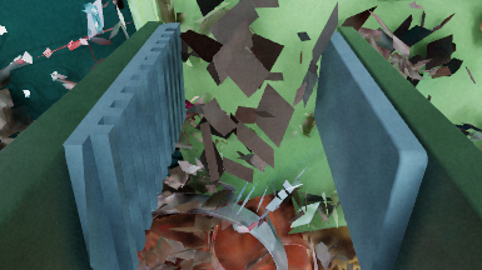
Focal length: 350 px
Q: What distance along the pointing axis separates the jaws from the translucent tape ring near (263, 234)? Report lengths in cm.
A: approx. 2.8 cm
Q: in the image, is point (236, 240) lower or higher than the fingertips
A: lower
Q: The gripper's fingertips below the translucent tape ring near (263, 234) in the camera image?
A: no
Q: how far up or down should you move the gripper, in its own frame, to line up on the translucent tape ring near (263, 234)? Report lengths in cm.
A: 8.8 cm down
